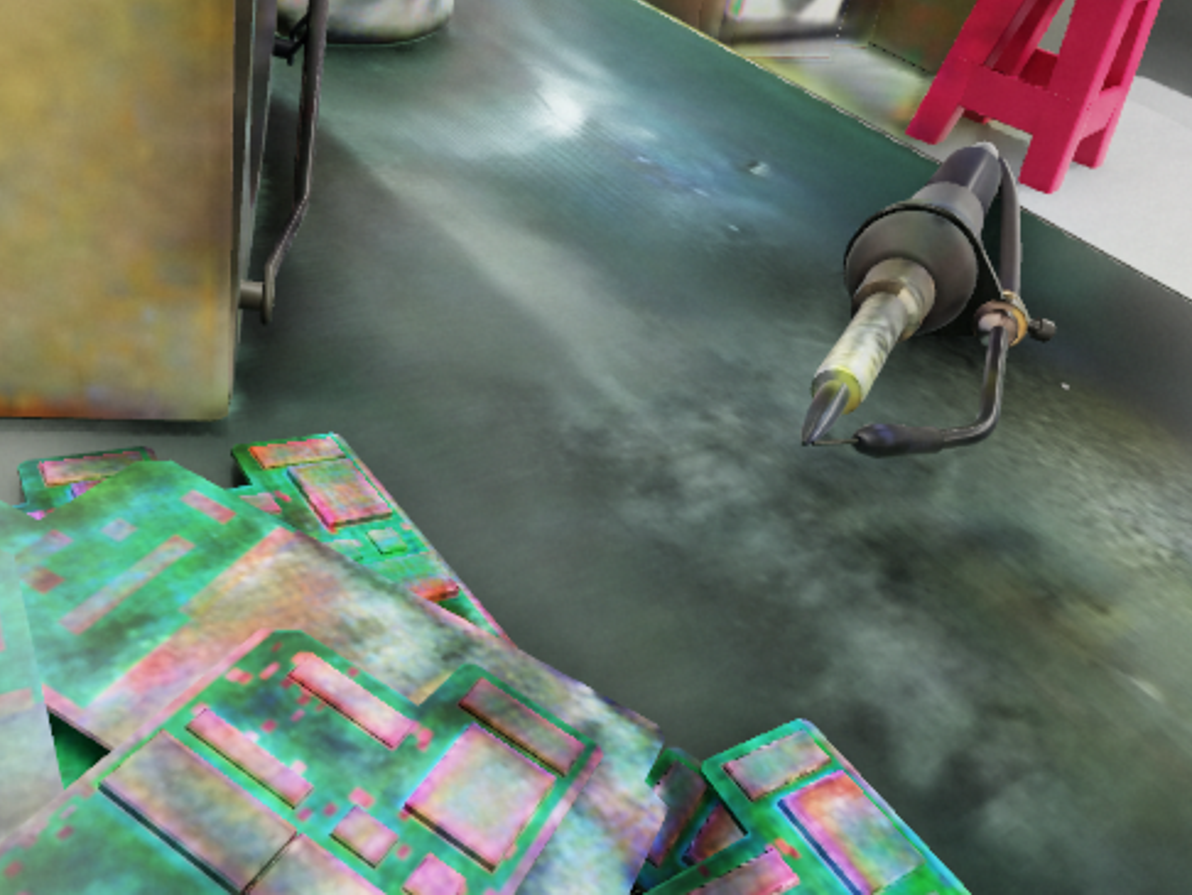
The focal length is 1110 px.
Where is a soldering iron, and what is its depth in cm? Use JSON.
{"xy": [901, 288], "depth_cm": 20.6}
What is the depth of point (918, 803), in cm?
14.0
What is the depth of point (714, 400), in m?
0.206
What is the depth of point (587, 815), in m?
0.118
